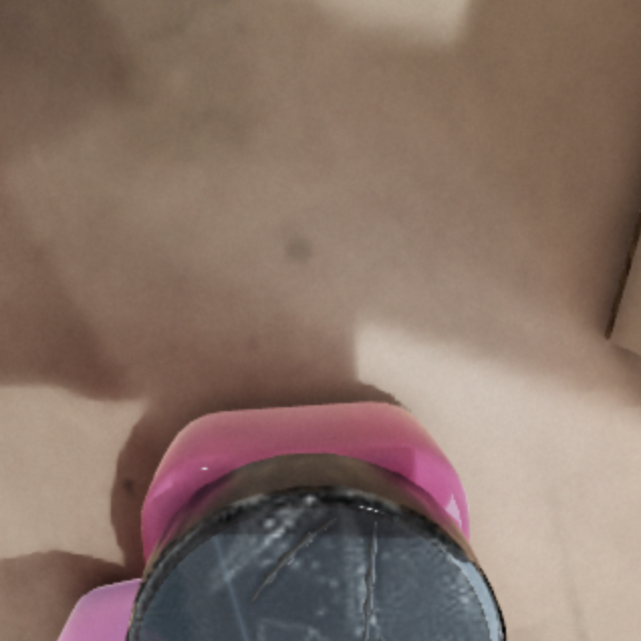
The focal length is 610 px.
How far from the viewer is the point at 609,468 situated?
0.214 meters

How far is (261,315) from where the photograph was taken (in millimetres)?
194

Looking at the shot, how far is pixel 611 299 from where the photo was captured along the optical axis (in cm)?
20.1

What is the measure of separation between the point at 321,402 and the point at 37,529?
107 mm

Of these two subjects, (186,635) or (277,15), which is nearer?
(186,635)

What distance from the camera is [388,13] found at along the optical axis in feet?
0.583

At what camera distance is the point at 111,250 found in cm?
18.6

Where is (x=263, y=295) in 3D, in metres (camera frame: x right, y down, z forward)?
(-0.019, -0.008, 0.193)

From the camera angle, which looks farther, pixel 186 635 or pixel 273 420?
pixel 273 420

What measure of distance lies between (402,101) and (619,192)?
0.072 meters

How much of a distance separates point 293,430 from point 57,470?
87 millimetres

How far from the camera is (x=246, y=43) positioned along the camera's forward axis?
176 mm

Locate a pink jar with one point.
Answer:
[244,438]

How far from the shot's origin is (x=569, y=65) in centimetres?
18.5

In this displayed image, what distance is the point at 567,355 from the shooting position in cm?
20.4

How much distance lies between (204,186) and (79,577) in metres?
0.142

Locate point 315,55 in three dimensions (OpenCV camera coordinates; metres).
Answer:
(-0.002, -0.078, 0.179)
